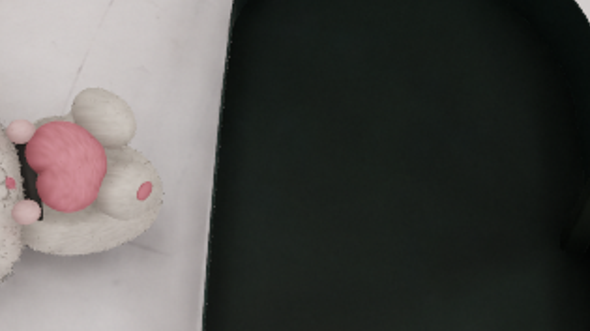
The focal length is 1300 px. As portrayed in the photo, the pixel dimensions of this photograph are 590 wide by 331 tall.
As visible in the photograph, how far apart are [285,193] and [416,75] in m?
0.088

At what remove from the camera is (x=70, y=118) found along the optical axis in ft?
1.439

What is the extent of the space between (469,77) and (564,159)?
0.053 meters

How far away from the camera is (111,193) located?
42.4 centimetres

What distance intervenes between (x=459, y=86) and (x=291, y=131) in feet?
0.263

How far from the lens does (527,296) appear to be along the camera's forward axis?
1.602ft

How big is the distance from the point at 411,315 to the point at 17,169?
151 millimetres

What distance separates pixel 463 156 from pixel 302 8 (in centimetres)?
9.6

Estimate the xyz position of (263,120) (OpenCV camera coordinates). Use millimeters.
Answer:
(-13, -18, 514)

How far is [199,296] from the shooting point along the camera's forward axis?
45.7 centimetres

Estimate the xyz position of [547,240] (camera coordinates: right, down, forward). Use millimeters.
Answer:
(98, 29, 506)

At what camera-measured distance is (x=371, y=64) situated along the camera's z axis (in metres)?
0.543

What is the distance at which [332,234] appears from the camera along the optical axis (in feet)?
1.600

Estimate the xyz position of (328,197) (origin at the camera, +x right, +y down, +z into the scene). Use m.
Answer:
(0.013, 0.012, 0.498)

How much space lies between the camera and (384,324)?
1.538 ft

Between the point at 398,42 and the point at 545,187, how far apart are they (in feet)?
0.295

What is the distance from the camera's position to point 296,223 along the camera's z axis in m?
0.487

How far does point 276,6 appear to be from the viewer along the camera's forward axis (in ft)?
1.811
